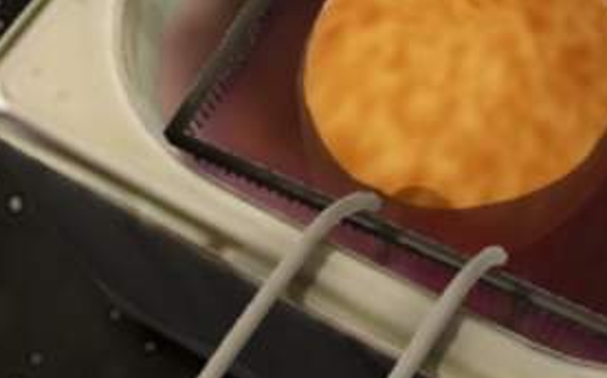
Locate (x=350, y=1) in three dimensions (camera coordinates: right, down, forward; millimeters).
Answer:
(10, -41, 244)

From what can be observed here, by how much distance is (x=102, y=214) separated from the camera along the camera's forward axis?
0.807ft

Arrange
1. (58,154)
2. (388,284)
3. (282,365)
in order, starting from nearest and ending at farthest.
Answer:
(388,284), (58,154), (282,365)

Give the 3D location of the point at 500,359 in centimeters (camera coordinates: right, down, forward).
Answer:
(3.5, 3.0, 19.5)

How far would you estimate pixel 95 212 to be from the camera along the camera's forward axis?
248 mm

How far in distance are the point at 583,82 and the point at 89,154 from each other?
10.2 cm

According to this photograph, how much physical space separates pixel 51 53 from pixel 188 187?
4.3 cm

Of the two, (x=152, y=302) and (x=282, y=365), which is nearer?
(x=282, y=365)

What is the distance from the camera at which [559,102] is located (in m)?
0.229

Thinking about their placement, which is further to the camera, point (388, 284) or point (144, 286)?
point (144, 286)

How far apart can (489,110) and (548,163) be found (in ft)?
0.059

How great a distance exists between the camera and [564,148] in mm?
232

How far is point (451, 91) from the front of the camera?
0.227m

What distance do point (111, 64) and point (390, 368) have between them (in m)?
0.084

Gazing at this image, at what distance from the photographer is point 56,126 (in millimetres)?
228

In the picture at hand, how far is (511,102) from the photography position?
226 millimetres

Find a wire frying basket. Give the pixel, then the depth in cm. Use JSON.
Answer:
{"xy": [232, 343], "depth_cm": 19.6}

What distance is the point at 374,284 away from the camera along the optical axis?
8.06 inches

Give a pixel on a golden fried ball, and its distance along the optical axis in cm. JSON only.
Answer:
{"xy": [506, 104], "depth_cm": 22.7}
